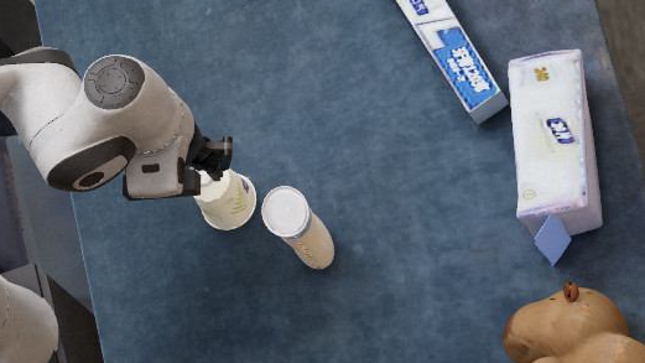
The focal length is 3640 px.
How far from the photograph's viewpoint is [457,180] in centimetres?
452.5

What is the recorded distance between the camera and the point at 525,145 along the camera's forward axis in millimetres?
4405

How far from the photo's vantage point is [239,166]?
15.129ft

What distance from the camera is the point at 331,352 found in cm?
449.8

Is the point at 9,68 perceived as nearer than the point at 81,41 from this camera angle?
Yes

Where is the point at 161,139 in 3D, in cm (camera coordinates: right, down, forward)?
(-18.9, -4.9, 427.3)

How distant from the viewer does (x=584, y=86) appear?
4.48m

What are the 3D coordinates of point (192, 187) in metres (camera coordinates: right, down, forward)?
(-0.154, 0.007, 4.310)

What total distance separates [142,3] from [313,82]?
266 mm

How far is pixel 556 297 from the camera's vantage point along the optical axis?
434.1 centimetres

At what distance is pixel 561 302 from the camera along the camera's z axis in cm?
432.6

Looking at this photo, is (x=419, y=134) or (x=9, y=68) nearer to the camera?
(x=9, y=68)

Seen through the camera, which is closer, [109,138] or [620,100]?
[109,138]

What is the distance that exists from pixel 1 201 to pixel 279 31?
45.3cm

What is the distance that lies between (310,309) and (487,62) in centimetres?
38.1

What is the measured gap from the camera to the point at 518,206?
172.34 inches

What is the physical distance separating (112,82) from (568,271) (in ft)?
2.11
